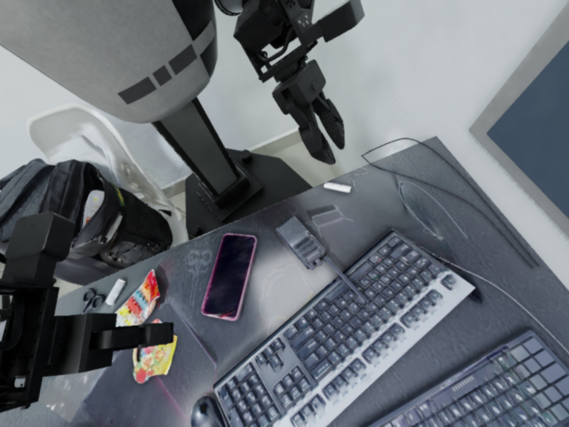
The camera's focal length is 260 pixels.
Ranking the phone at column 235, row 256 and the spot at pixel column 73, row 76 by distance from the camera, which comes out farther?
It's the phone at column 235, row 256.

Report the depth value at the spot at pixel column 176, row 273. Round it.
The camera is 22 in from the spot at pixel column 176, row 273.

What depth does the camera see the spot at pixel column 437, row 325 at? Round it.
Depth: 19 in.

Of the spot at pixel column 145, row 305 and the spot at pixel column 426, row 310, which one is farther from the camera?
The spot at pixel column 145, row 305 is the farther one.

Distance from camera to the spot at pixel column 102, row 12: does it exceed 20 in? Answer yes or no.
no

Could you estimate how far the spot at pixel column 111, row 304 is from the camera? Round it.
Depth: 22 in.

Give me the direct distance from the phone at column 235, row 256 to the spot at pixel column 176, row 273. Round it.
roughly 6 in

Distance of the spot at pixel column 102, row 12 relative to the spot at pixel column 111, row 304? Round it.
Around 21 in.

